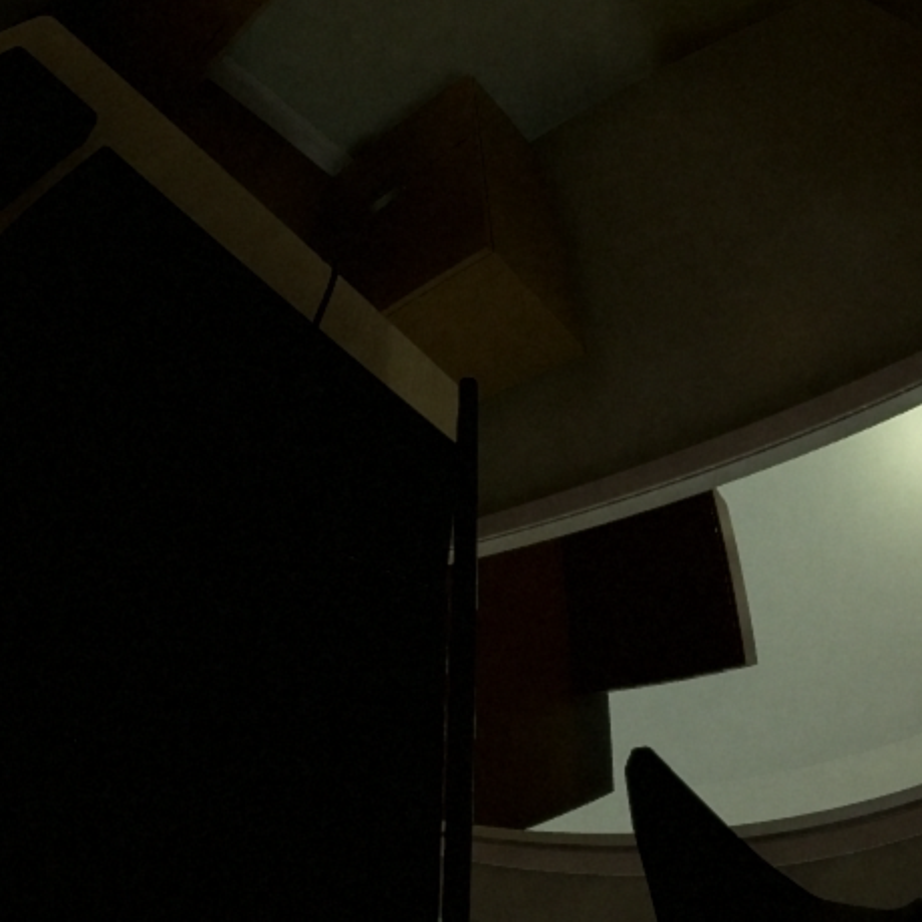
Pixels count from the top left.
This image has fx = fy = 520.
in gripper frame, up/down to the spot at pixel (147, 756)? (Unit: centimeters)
6.5 cm down.

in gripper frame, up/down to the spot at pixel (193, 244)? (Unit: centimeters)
12.1 cm up.

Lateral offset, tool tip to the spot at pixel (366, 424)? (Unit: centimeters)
5.7 cm to the left.

